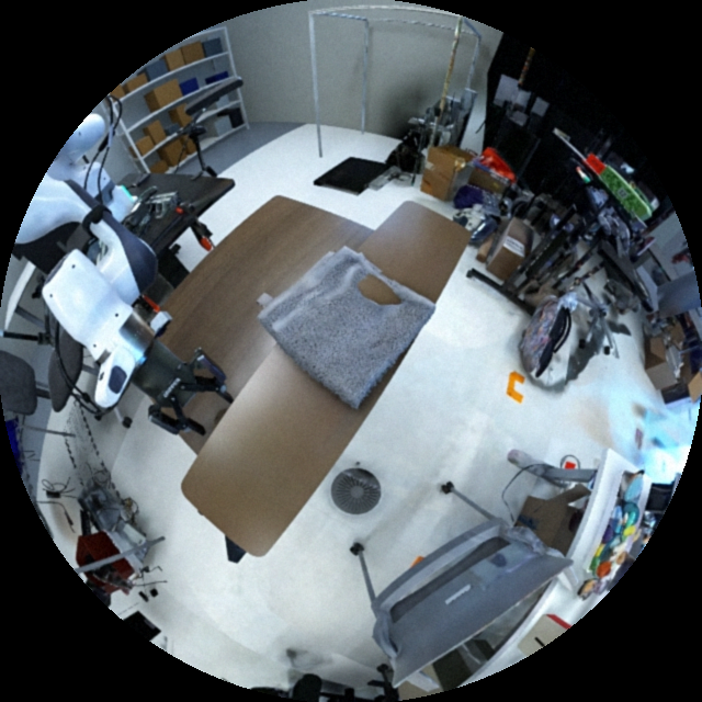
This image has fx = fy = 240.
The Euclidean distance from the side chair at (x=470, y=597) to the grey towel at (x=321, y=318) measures 27.0 inches.
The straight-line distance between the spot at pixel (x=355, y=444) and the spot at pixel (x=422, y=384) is 16.8 inches.
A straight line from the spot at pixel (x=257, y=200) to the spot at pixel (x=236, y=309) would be 65.8 inches long.
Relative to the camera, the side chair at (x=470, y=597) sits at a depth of 12.0 inches.
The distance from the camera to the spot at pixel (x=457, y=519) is 35.8 inches.
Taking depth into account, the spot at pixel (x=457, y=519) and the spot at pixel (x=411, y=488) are 12.3 inches apart.
